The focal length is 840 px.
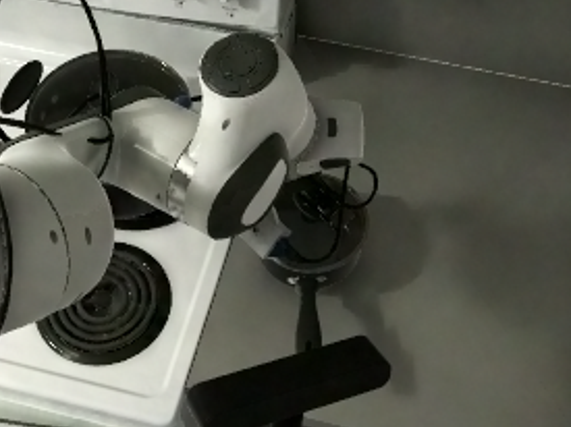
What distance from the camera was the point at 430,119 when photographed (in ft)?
4.275

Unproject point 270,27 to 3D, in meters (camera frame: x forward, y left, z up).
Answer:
(1.195, 0.021, 0.257)

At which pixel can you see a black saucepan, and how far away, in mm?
[304, 282], 1063 mm

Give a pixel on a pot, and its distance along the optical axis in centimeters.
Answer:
[17,92], 118.1 centimeters

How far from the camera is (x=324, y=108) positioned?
85.9cm

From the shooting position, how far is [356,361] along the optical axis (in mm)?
708

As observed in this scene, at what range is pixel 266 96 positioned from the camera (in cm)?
72.3

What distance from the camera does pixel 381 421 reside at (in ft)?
3.439

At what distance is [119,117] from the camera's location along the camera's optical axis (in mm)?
763

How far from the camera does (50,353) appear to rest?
3.598 ft

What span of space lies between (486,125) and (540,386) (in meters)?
0.421

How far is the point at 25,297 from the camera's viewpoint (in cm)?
51.3

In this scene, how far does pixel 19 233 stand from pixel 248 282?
0.659 meters

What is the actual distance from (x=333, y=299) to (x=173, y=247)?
0.240 m

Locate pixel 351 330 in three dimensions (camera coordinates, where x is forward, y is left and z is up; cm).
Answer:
(111.5, -8.9, -15.8)
